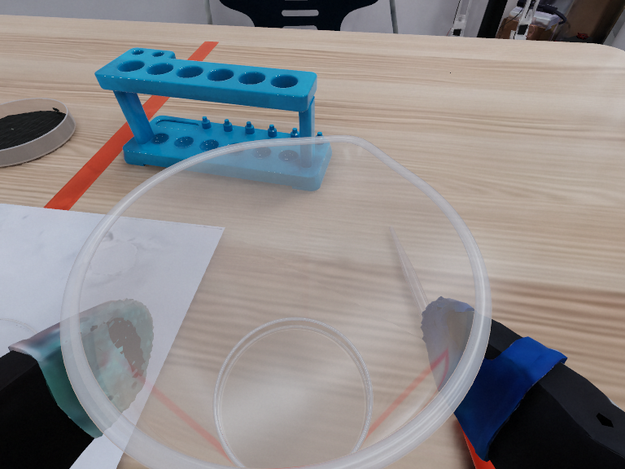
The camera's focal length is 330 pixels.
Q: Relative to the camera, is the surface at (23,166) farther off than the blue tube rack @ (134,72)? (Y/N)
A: Y
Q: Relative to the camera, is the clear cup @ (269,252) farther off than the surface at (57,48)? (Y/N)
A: N
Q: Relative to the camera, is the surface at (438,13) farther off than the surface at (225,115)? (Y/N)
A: Y
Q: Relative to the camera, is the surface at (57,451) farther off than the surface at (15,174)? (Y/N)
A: N
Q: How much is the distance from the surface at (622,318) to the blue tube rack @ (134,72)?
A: 33.1 centimeters
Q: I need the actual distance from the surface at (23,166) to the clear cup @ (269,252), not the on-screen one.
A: 27.6 centimeters
